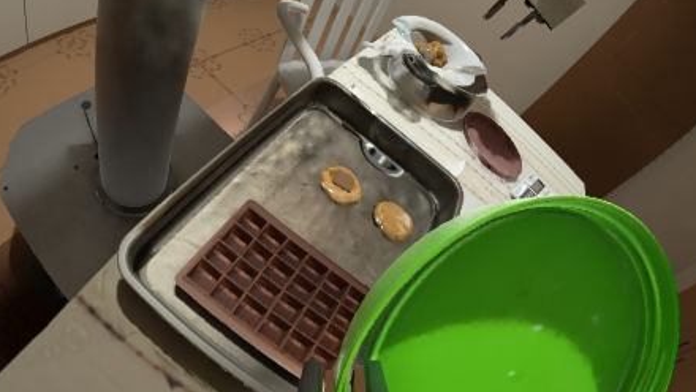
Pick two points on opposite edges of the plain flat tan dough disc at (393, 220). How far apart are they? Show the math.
True span ~ 6.3 cm
Opposite edges: (378, 205), (409, 237)
Apparent span = sqrt((409 - 378)**2 + (237 - 205)**2) = 45 px
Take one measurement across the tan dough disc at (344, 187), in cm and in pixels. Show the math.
True span ~ 6.1 cm
Opposite edges: (325, 169), (357, 200)
Apparent span = sqrt((357 - 325)**2 + (200 - 169)**2) = 45 px
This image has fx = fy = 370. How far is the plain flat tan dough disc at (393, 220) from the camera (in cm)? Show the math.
Depth = focal length * true span / apparent span = 370 * 6.3 / 45 = 51.8 cm
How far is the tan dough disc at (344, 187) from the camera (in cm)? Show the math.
Depth = focal length * true span / apparent span = 370 * 6.1 / 45 = 50.2 cm
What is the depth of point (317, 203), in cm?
47.3
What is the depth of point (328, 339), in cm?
37.2
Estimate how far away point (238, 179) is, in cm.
43.8
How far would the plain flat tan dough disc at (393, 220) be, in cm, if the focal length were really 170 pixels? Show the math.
Depth = focal length * true span / apparent span = 170 * 6.3 / 45 = 23.8 cm
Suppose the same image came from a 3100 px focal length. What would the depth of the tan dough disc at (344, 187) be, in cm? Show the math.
Depth = focal length * true span / apparent span = 3100 * 6.1 / 45 = 420.2 cm
